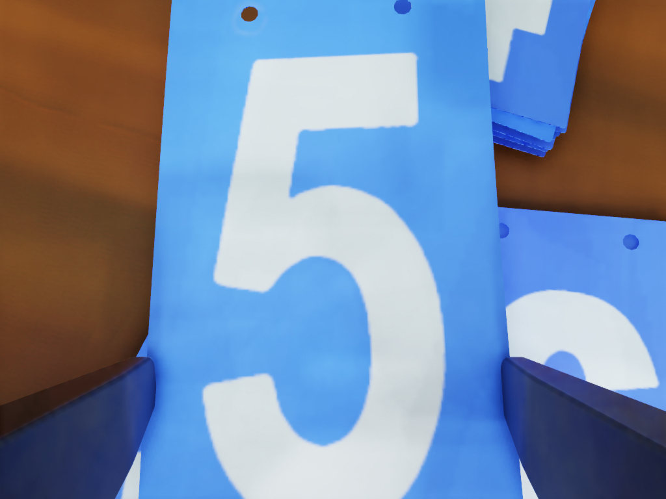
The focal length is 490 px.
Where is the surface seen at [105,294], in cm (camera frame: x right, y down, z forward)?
(-7.2, 1.4, 15.5)

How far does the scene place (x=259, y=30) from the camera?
0.122 m

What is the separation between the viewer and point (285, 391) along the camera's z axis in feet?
0.338

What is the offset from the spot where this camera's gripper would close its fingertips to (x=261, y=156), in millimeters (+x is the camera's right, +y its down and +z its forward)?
(-14, -50, 11)

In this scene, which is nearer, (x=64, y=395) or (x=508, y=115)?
(x=64, y=395)

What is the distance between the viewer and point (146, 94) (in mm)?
173

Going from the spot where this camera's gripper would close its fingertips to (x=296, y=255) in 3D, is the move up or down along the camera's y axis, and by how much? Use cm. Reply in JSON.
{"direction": "up", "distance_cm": 2.7}

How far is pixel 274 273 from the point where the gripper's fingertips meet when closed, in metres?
0.026

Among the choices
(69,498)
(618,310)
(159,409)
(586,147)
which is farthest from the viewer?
(586,147)

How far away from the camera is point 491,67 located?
0.152 meters

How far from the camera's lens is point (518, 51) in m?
0.154

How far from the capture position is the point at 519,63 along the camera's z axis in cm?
15.3

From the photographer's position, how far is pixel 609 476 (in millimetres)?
68

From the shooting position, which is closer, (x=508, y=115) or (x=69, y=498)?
(x=69, y=498)

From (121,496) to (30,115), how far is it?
129mm

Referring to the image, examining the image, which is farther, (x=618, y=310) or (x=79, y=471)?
(x=618, y=310)

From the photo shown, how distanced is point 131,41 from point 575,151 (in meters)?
0.162

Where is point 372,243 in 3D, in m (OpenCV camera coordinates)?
(0.009, -0.001, 0.110)

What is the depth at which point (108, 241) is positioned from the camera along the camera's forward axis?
6.27 inches

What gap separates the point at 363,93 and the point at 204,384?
0.076m

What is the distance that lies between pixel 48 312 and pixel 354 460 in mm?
110

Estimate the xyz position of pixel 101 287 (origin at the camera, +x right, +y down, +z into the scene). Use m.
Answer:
(-0.073, 0.012, 0.155)

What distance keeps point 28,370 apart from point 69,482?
92mm

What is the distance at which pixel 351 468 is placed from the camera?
9.9 centimetres

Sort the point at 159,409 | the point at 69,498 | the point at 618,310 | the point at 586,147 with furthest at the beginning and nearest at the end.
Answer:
the point at 586,147 > the point at 618,310 > the point at 159,409 > the point at 69,498

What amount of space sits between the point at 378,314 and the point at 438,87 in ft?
0.184

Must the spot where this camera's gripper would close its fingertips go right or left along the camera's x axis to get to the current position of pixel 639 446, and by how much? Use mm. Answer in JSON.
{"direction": "right", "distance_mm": 41}
